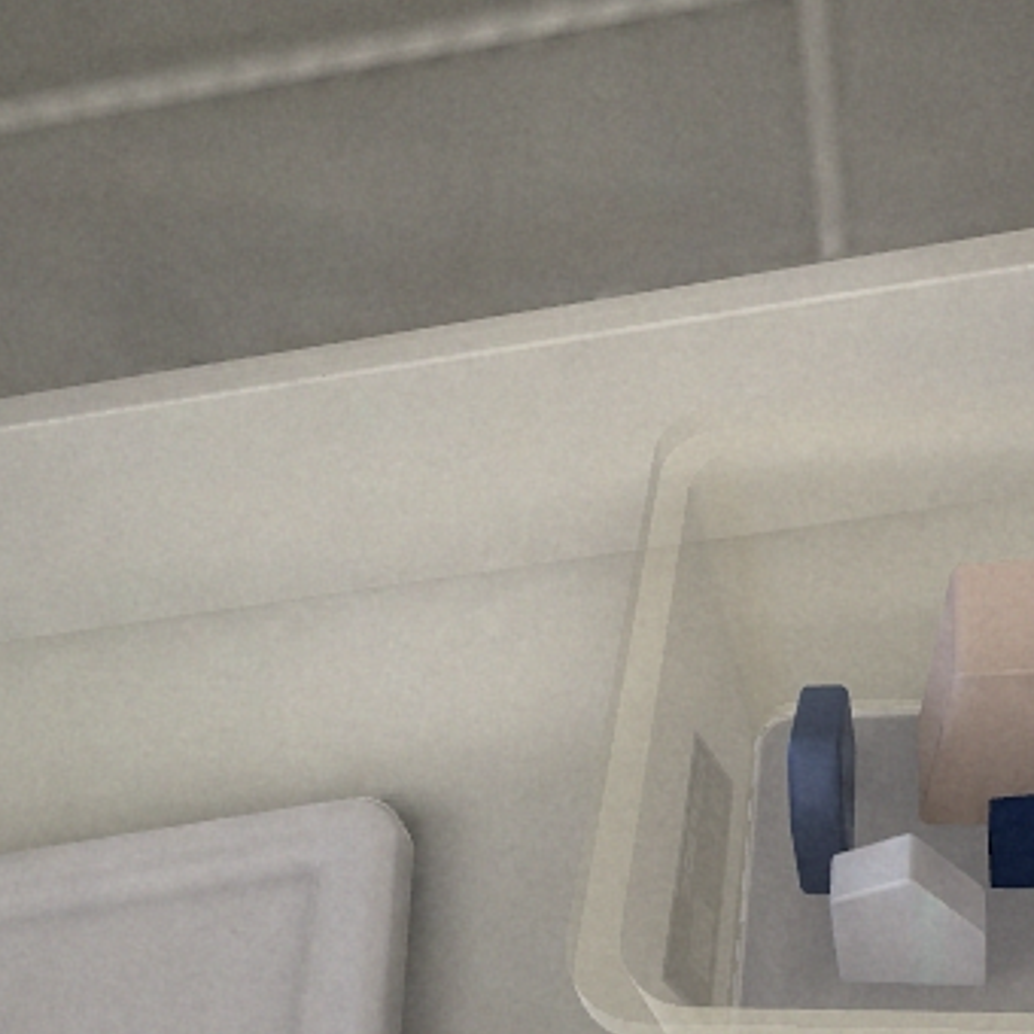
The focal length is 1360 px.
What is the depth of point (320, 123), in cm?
43.3
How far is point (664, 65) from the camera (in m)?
0.42
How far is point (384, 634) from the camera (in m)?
0.54
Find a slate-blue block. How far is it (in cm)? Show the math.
Location: (822, 767)
Endpoints: (822, 684), (822, 894)
Apparent size = 894 - 684 = 210 px
Physical size: about 6.4 cm
Distance from the camera = focal length * physical size / apparent size = 1360 * 6.4 / 210 = 41.4 cm
